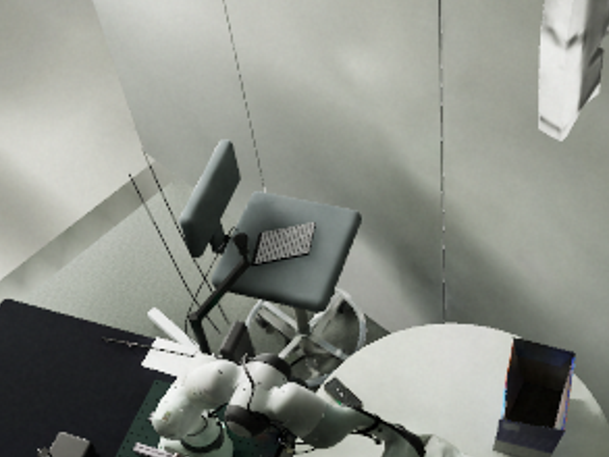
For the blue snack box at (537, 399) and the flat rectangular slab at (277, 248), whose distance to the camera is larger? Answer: That would be the flat rectangular slab.
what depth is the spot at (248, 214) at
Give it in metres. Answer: Approximately 3.89 meters.
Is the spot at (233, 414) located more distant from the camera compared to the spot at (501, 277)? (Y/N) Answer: N
